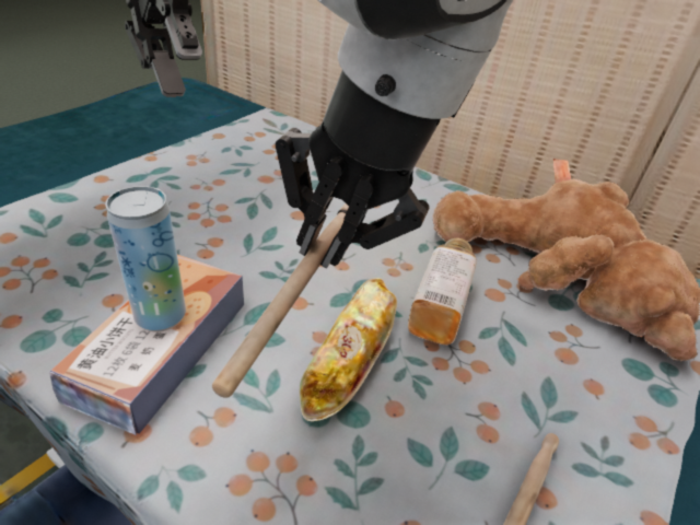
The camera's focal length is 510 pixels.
[request] Guess how far the drink bottle at (429, 313) is from the lens. I need it in millimetres. Number only.
[reply] 593
[request] More than 1000 millimeters between the camera and the golden snack packet at (354, 348)? True or false?
[reply] false
[request] Depth of the brown plush toy at (658, 293) from the viewer? I need it in millimetres. Number only.
[reply] 586
[request] What is the depth value of the point at (430, 340)? I need it in millimetres. Number only.
[reply] 616
[request] Who's farther from the camera here, the blue can at (152, 288) or the point at (613, 132)?
[reply] point at (613, 132)
[request] Is the distance from the camera to the point at (10, 492) greater than the distance to the wooden stick at (233, 376)? True or false?
[reply] true
[request] If I'm looking through this camera, how far away is the point at (240, 353)? I need it in millimetres. Number only.
[reply] 360
